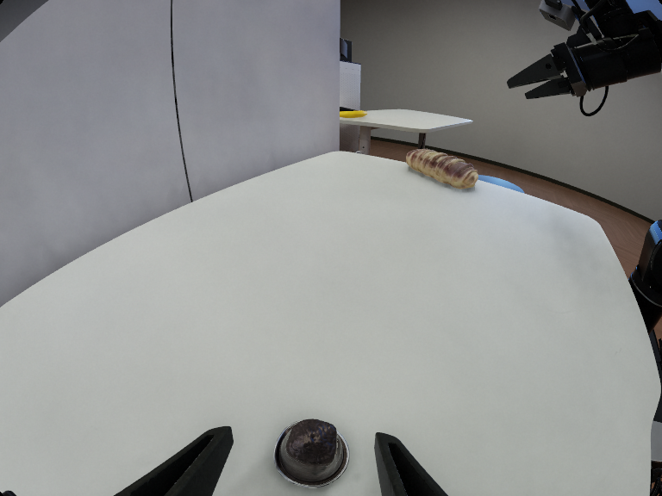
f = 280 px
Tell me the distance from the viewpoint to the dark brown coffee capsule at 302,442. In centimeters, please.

About 9.4 centimeters

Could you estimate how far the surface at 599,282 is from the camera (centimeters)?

About 21.6 centimeters

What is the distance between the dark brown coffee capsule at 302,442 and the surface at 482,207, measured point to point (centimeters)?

About 39.3 centimeters

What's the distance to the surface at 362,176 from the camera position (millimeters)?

About 478 millimeters

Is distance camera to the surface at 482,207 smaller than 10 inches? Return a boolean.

False

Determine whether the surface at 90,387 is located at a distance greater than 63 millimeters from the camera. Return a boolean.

True

